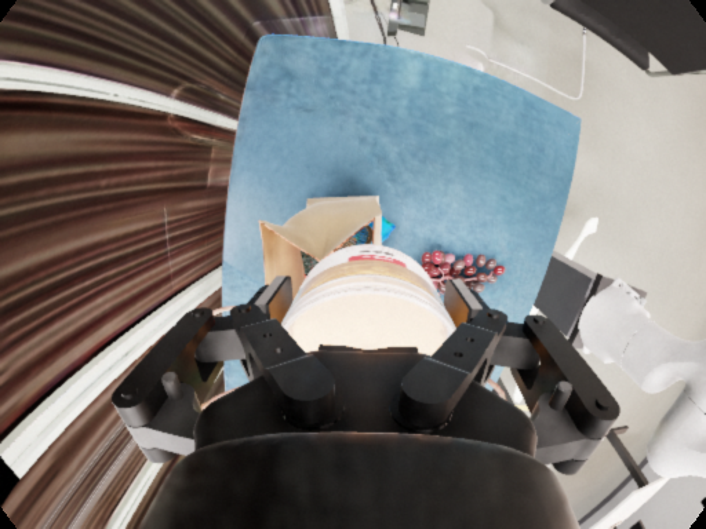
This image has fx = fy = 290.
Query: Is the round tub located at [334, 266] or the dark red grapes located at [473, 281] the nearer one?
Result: round tub
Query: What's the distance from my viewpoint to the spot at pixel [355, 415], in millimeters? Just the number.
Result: 61
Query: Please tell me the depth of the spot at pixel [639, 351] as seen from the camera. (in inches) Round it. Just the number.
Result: 13
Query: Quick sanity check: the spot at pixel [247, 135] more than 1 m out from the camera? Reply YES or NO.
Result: NO.
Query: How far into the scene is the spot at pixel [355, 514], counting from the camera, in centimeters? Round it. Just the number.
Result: 2
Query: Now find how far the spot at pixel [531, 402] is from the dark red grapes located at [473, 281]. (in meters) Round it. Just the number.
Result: 0.42
